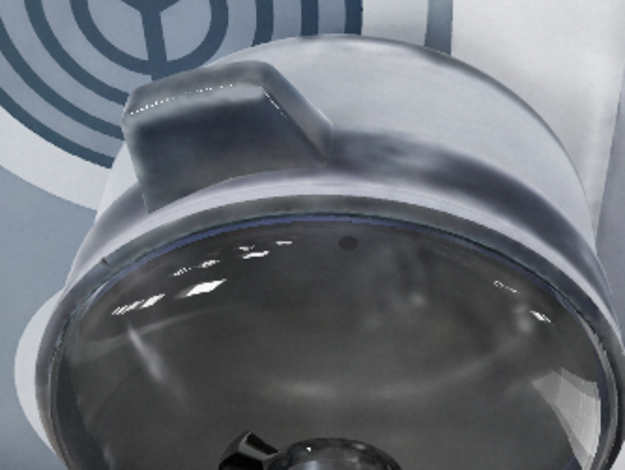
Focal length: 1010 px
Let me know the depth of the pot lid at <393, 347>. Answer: Roughly 0.175 m.
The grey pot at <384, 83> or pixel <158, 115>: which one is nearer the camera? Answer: Pixel <158, 115> is closest.
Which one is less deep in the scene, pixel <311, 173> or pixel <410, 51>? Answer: Looks like pixel <311, 173>.
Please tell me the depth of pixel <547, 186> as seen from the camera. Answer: Maybe 0.202 m.
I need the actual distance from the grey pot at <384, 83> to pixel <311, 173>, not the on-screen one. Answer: Straight line: 0.035 m.
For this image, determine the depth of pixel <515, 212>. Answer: Looks like 0.181 m.
